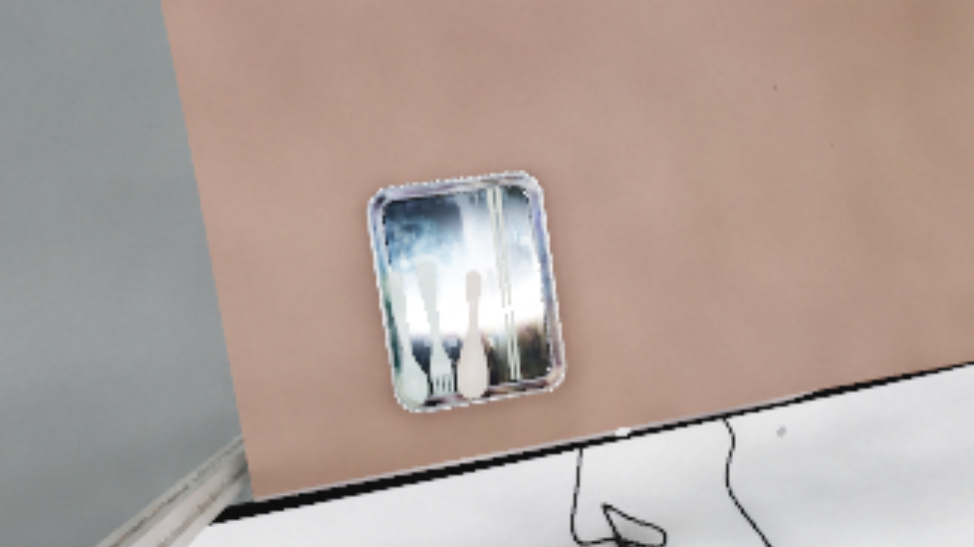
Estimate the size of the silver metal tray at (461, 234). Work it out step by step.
Real size ≈ 25.7 cm
Edge pixels: (451, 179), (483, 402)
Size in the image = √((483 - 451)² + (402 - 179)²) = 225 px
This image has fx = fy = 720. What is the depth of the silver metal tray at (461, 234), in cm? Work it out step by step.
Depth = focal length · real size / size in the image = 720 · 25.7 / 225 = 82.2 cm
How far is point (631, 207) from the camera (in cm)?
86.2
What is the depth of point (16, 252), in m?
1.428
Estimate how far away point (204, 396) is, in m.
1.489
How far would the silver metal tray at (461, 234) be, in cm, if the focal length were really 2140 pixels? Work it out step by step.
Depth = focal length · real size / size in the image = 2140 · 25.7 / 225 = 244.4 cm
